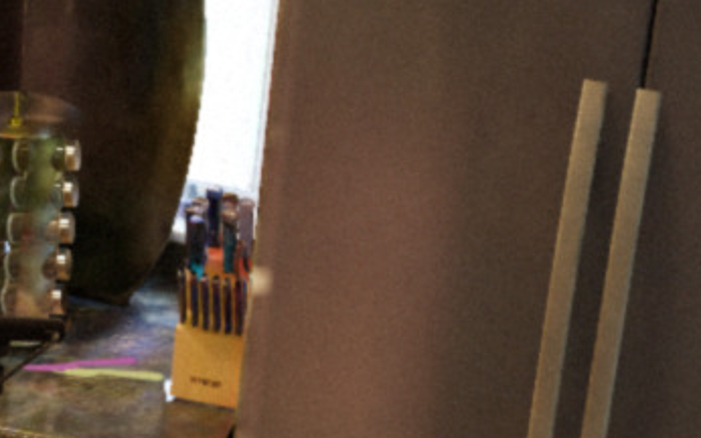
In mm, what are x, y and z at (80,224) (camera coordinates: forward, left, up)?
(4706, 416, -8)

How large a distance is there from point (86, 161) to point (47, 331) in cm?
81.3

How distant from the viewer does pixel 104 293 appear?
185.08 inches

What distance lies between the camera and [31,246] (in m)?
4.443

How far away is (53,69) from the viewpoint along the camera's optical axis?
4.655 meters

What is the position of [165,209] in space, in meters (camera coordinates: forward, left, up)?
(4.704, 0.285, 0.014)

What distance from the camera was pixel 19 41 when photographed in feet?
15.368

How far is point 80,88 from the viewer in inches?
183.94

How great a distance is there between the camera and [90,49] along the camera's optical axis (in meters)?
4.661

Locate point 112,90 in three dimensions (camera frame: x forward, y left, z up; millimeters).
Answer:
(4685, 364, 197)

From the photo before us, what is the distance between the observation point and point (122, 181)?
15.444 feet

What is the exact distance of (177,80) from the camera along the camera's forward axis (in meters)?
4.681

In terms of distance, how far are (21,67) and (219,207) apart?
0.529 meters

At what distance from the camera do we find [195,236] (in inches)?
167.92
